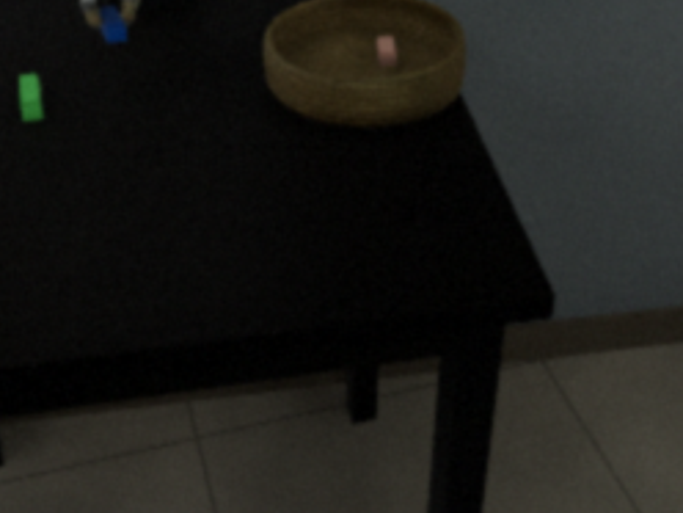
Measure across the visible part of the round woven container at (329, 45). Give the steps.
True size ~ 20.1 cm
Edge pixels: (264, 59), (465, 59)
Apparent size = 465 - 264 = 201 px
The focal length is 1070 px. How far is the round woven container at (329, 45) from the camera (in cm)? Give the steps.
Depth = focal length * true size / apparent size = 1070 * 20.1 / 201 = 107.0 cm
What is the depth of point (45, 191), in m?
0.95
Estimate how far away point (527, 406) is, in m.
1.76
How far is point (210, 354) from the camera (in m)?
0.81
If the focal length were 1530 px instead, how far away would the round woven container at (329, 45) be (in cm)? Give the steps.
Depth = focal length * true size / apparent size = 1530 * 20.1 / 201 = 153.0 cm
